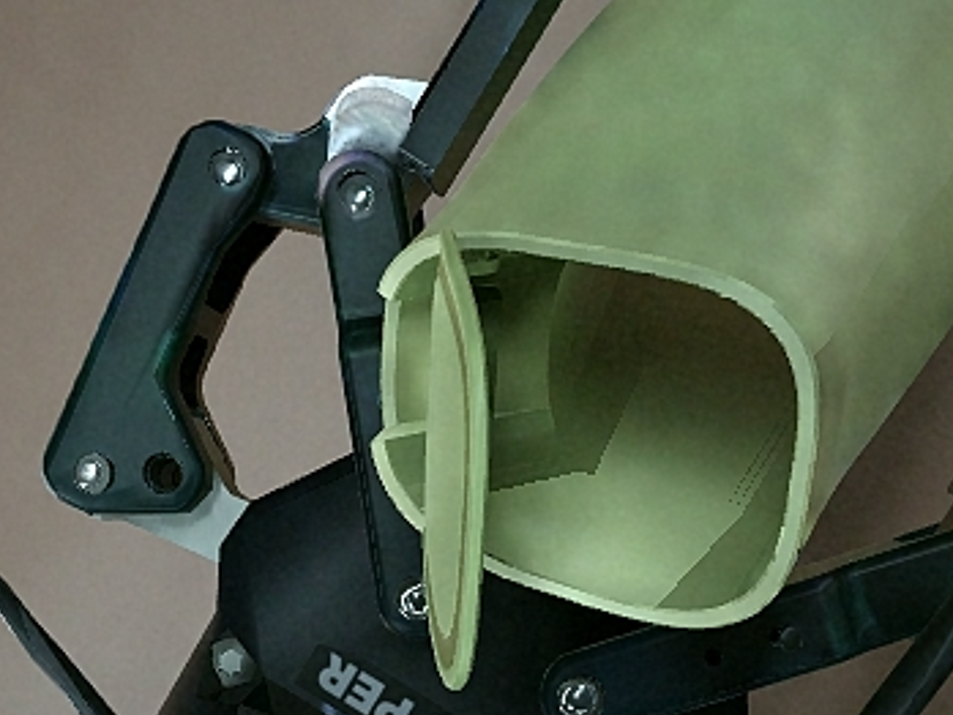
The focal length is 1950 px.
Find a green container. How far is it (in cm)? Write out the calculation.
Location: (883, 72)
Edge pixels: (494, 140), (897, 402)
Span in the image = sqrt((897 - 494)**2 + (402 - 140)**2) = 481 px
Actual span ~ 5.6 cm
Distance from the camera = focal length * actual span / span in the image = 1950 * 5.6 / 481 = 22.7 cm
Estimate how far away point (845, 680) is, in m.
0.460
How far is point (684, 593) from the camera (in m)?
0.207
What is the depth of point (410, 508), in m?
0.216
